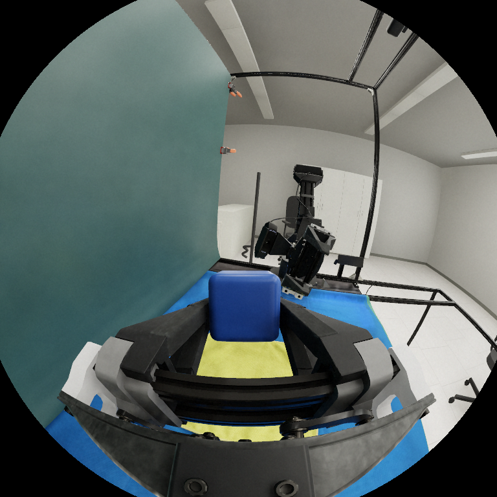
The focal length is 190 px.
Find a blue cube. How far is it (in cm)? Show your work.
Pixel: (248, 307)
Edges: (209, 306), (280, 306)
Size in the image = 280 - 209 = 71 px
Physical size ≈ 4.4 cm
Distance = focal length * physical size / size in the image = 190 * 4.4 / 71 = 11.8 cm
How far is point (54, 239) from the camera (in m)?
0.189
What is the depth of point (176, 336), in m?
0.072
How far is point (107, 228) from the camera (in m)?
0.310
